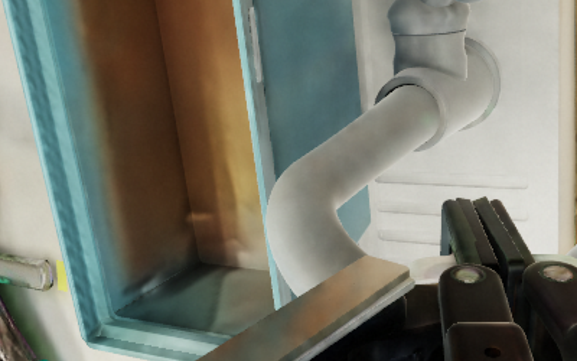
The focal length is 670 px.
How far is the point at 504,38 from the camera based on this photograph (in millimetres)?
326

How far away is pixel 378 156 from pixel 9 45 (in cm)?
126.5

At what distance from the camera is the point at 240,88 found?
28.7cm

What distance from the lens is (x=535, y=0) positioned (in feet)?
1.029

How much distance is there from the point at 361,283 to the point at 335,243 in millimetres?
48

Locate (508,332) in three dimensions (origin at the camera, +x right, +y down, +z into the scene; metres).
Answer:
(0.033, 0.023, 0.099)

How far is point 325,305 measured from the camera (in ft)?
0.362

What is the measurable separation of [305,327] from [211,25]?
0.203 meters

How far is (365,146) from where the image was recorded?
0.220 m

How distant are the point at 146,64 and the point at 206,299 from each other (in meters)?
0.106

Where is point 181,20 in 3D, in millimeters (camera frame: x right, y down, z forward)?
(-46, -69, 291)

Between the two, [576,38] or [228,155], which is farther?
[576,38]

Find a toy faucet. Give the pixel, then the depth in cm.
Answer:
(328, 174), 19.5 cm

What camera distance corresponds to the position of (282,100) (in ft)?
0.802

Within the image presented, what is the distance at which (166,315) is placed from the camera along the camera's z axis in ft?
0.952

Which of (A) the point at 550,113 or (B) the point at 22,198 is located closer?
(A) the point at 550,113

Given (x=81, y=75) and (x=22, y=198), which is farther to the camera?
(x=22, y=198)

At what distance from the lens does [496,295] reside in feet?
0.382
